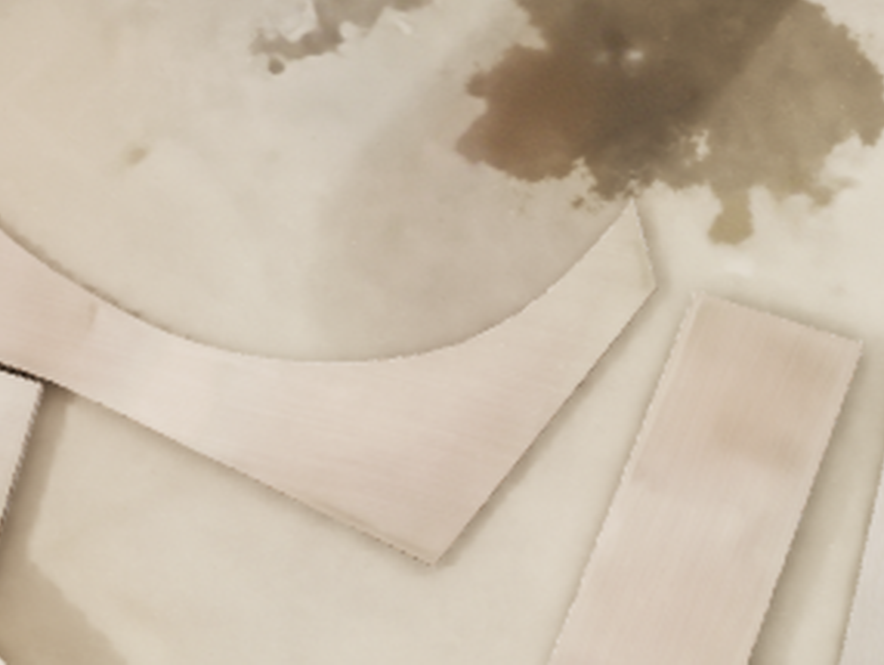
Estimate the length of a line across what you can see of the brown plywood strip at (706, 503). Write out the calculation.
Real span ~ 12.4 cm
Opposite edges: (624, 473), (793, 535)
Apparent span = sqrt((793 - 624)**2 + (535 - 473)**2) = 180 px
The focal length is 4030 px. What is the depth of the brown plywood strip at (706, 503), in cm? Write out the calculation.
Distance = focal length * real span / apparent span = 4030 * 12.4 / 180 = 277.6 cm
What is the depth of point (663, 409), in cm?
278.8
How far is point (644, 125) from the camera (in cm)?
284.3
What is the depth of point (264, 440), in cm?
279.4
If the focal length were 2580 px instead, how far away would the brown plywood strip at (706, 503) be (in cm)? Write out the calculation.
Distance = focal length * real span / apparent span = 2580 * 12.4 / 180 = 177.7 cm
